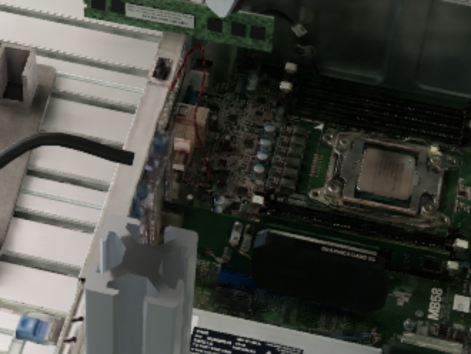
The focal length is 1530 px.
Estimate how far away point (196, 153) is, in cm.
114.4
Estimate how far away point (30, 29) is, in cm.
125.1
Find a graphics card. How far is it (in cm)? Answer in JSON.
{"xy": [293, 257], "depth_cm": 100.6}
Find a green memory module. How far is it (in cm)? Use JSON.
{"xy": [160, 16], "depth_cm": 101.2}
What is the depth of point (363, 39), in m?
1.178
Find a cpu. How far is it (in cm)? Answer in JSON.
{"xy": [378, 184], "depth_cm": 112.3}
